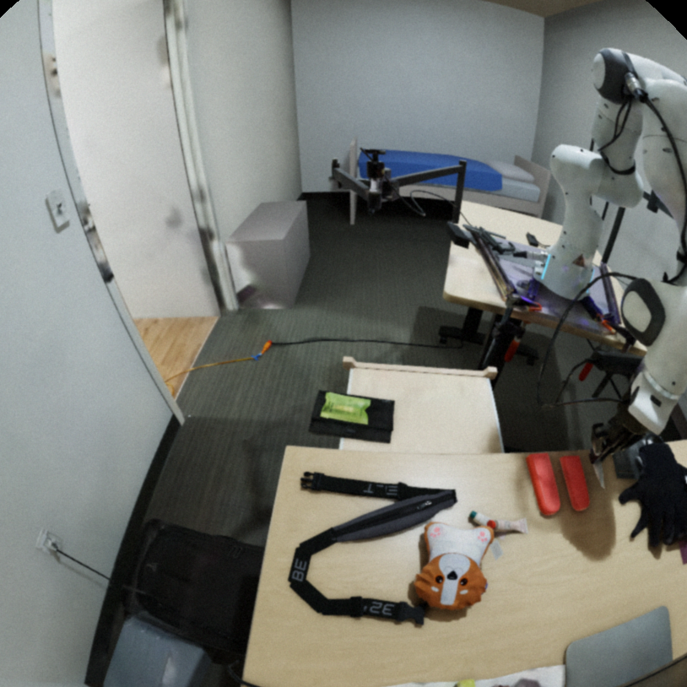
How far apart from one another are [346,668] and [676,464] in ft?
2.30

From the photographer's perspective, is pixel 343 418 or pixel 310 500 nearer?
pixel 310 500

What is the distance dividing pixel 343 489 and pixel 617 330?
81.1 centimetres

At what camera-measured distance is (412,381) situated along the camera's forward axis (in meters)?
0.76

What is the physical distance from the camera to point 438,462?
52.4 centimetres

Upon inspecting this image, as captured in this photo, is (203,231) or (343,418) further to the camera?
(203,231)

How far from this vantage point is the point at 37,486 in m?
0.58

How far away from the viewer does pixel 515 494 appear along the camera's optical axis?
0.47 meters

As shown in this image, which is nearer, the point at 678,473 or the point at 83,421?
the point at 678,473

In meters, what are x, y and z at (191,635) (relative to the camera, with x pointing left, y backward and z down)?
(0.441, -0.621, 0.843)

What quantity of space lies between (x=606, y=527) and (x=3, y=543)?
4.453 ft

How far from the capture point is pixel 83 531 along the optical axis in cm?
72.6

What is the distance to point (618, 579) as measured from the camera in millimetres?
313

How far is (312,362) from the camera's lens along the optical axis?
1.80 m

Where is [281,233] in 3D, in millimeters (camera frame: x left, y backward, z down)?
(372, -1917, -672)

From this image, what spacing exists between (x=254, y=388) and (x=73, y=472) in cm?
101.1

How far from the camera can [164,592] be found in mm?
711
